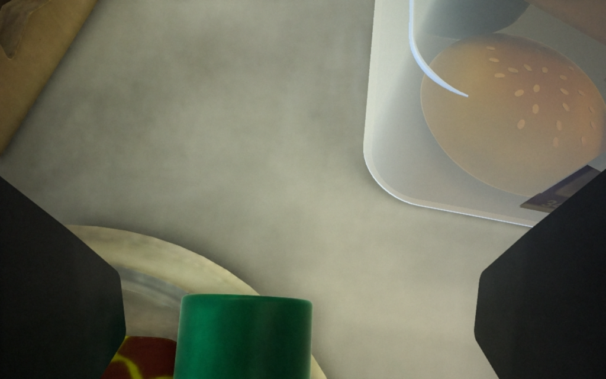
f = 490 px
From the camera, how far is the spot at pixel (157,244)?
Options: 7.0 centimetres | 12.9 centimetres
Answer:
12.9 centimetres
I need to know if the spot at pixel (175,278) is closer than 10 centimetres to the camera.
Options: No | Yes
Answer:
No
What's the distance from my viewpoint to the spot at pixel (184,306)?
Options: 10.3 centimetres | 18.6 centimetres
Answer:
10.3 centimetres
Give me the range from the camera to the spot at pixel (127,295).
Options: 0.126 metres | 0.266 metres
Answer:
0.126 metres
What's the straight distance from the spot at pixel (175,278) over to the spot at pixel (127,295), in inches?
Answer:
0.5 inches.
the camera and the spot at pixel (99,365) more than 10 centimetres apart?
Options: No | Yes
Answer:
No
